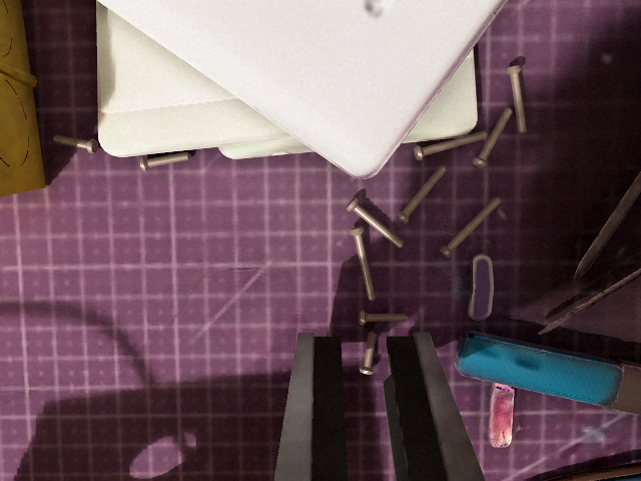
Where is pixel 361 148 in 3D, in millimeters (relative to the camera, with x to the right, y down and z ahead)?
(11, -25, 151)

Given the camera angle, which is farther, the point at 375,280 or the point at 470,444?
the point at 375,280

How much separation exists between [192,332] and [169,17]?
9.4 cm

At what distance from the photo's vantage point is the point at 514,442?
0.178m

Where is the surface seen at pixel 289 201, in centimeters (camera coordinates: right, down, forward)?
(-1.0, -1.2, 17.1)

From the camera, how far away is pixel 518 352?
6.56 inches

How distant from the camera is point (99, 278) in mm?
174

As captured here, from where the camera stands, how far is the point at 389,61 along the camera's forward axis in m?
0.149

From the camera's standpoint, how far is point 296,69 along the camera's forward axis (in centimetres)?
14.9

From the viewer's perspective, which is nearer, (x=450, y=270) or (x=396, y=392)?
(x=396, y=392)

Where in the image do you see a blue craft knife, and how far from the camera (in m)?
(600, 386), 0.167 m

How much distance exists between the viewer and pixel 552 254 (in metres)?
0.172

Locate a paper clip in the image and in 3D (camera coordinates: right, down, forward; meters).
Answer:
(482, 294), at (0.050, 0.017, 0.170)

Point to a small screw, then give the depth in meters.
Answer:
[369, 360], 0.171 meters

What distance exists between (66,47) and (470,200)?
0.133 meters

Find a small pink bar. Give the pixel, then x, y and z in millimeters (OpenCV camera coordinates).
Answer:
[502, 436], at (58, 62, 174)

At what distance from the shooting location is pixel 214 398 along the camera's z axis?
0.177 metres

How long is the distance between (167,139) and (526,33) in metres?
0.112

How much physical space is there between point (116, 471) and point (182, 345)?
4.8 cm

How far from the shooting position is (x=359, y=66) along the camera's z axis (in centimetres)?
14.9

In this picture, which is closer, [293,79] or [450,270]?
[293,79]
